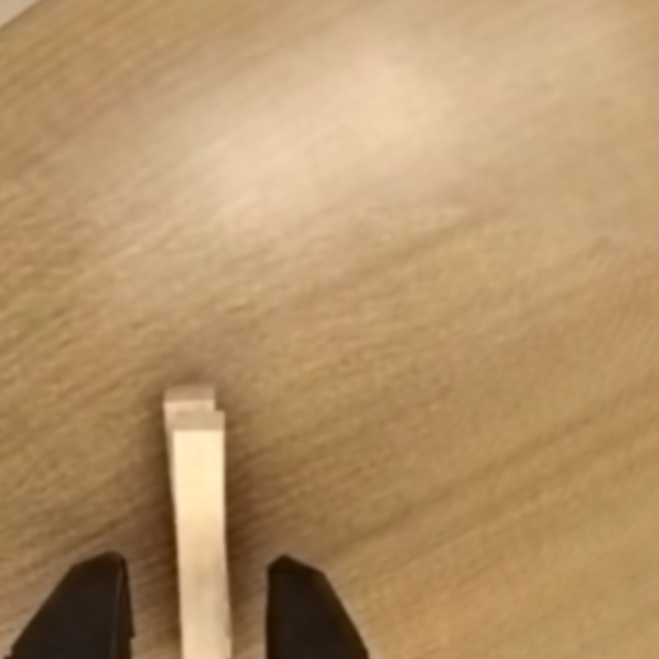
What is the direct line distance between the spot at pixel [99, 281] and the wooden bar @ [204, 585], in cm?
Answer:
around 6.9 cm
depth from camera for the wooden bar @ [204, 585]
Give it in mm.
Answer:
around 171 mm
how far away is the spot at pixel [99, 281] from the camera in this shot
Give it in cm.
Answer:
around 17.1 cm
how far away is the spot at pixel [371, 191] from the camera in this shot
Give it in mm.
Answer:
around 171 mm
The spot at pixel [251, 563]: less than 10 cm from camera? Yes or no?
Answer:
no
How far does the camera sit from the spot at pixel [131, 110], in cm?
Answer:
around 16.1 cm
